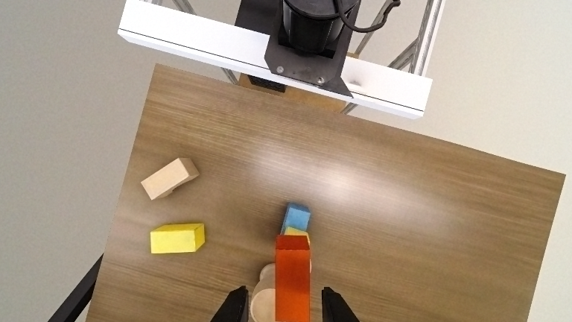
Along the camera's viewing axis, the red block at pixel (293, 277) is 0.150 metres out.
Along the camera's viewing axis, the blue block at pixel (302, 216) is 0.239 metres out.
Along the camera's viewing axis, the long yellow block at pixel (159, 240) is 0.243 metres out.
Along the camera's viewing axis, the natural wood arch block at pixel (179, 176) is 0.242 metres out.
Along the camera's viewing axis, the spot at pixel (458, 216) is 0.266 metres out.
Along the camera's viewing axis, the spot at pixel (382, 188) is 0.267 metres out.
